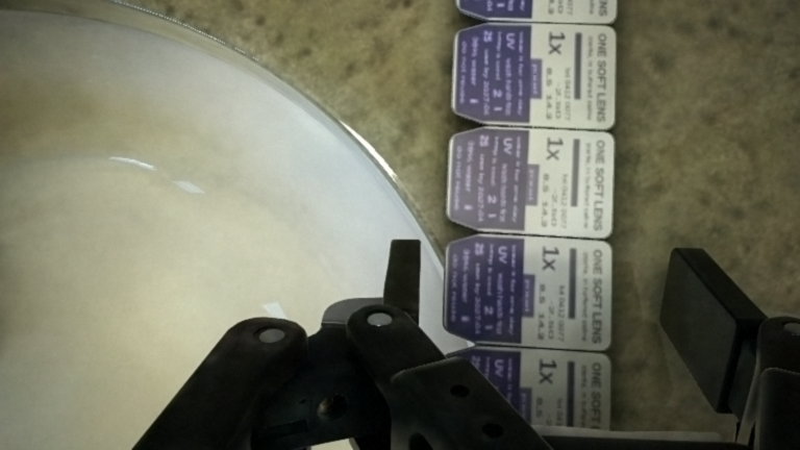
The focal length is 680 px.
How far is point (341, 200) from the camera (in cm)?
25.2
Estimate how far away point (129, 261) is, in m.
0.33
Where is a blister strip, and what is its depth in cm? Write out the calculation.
Pixel: (505, 185)
Opposite edges: (457, 115), (615, 119)
Size in the image = √((615 - 457)² + (119 - 115)²) = 158 px
Physical size ≈ 4.2 cm
Depth = focal length · physical size / size in the image = 680 · 4.2 / 158 = 18.1 cm
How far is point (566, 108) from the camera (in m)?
0.18
